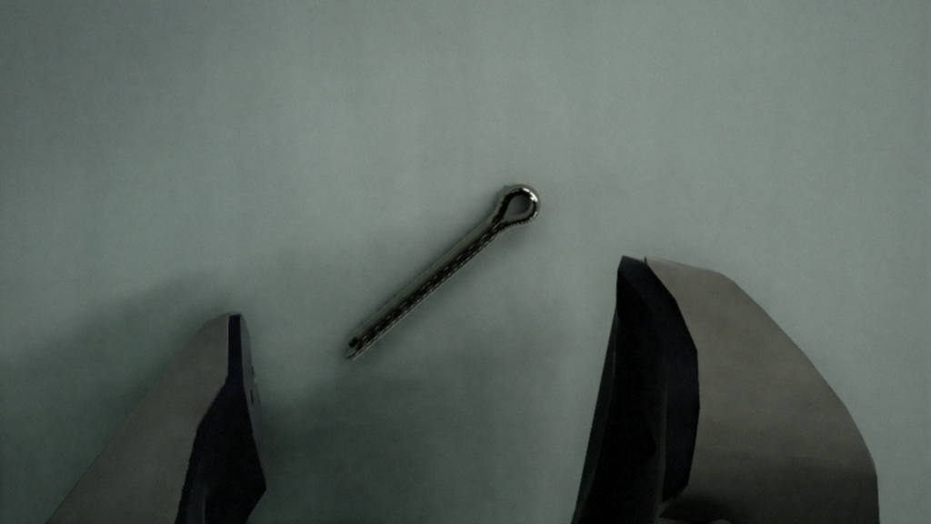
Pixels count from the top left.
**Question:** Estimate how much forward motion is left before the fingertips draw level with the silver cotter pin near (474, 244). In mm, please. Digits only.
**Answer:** 13

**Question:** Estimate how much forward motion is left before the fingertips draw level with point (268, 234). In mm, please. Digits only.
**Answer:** 16

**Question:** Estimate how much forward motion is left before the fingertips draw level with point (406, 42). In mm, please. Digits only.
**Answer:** 27

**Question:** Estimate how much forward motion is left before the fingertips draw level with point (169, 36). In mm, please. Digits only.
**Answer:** 27

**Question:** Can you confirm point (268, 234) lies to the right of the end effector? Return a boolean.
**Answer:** false

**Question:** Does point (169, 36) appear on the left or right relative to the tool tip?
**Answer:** left

